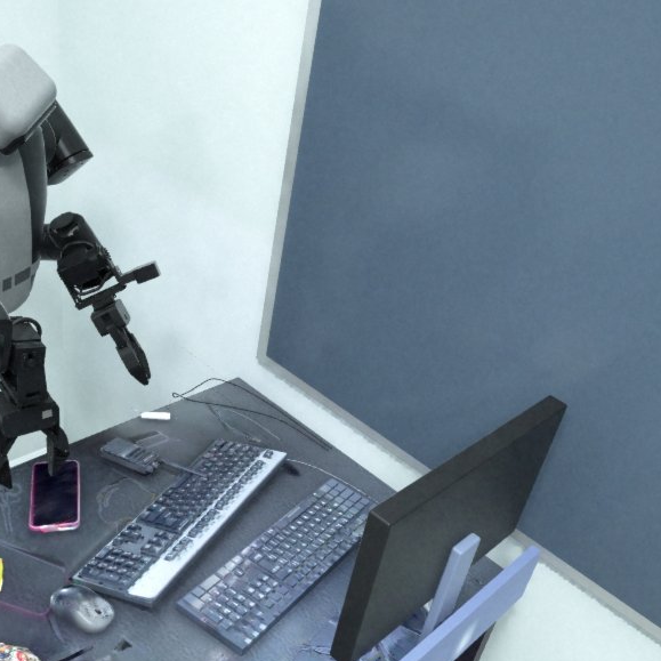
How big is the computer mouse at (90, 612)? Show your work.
True size ≈ 10.2 cm
Edge pixels: (55, 591), (110, 624)
Size in pixels = √((110 − 55)² + (624 − 591)²) = 64 px
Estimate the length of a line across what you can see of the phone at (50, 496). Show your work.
True size ≈ 8.2 cm
Edge pixels: (31, 496), (79, 496)
Size in pixels = 79 − 31 = 48 px
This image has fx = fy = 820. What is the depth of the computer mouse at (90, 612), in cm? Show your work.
Depth = focal length × true size ÷ size in pixels = 820 × 10.2 ÷ 64 = 130.7 cm
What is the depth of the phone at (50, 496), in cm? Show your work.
Depth = focal length × true size ÷ size in pixels = 820 × 8.2 ÷ 48 = 140.1 cm
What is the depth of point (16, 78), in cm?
124.1
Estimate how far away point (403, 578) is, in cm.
112.9
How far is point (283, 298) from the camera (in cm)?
169.3
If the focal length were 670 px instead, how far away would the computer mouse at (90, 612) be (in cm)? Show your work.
Depth = focal length × true size ÷ size in pixels = 670 × 10.2 ÷ 64 = 106.8 cm
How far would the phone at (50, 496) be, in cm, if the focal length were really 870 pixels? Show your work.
Depth = focal length × true size ÷ size in pixels = 870 × 8.2 ÷ 48 = 148.6 cm
